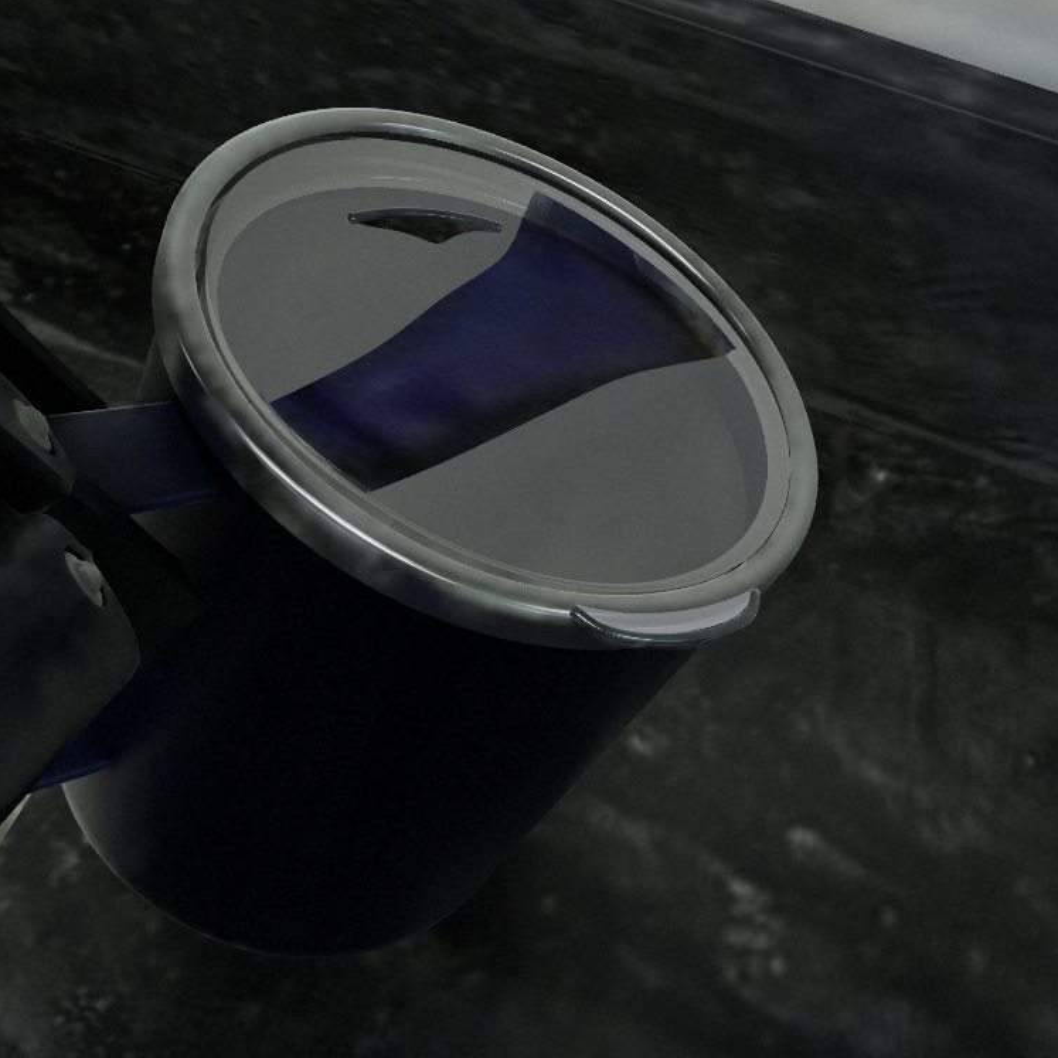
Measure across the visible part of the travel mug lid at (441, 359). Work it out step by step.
Actual size ≈ 8.6 cm
Edges: (175, 199), (786, 566)
Apparent size = √((786 - 175)² + (566 - 199)²) = 713 px
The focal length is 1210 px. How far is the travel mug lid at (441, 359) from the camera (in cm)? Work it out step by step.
Depth = focal length × actual size / apparent size = 1210 × 8.6 / 713 = 14.6 cm
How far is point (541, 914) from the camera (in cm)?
25.1
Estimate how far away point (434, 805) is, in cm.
16.2
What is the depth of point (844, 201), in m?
0.28
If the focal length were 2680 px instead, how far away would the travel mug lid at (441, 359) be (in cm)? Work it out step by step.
Depth = focal length × actual size / apparent size = 2680 × 8.6 / 713 = 32.3 cm
